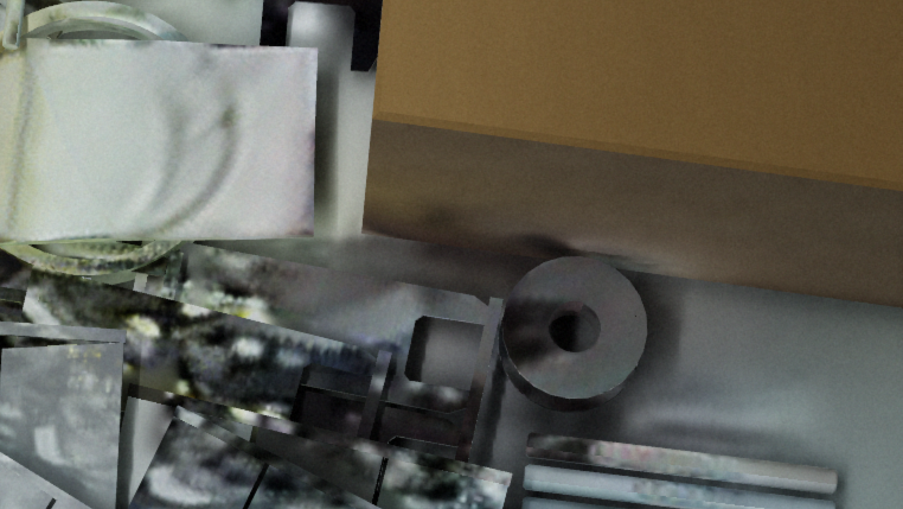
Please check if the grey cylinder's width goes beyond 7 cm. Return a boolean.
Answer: false
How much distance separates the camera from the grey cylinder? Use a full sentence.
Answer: Relative to the camera, the grey cylinder sits at a depth of 125 cm.
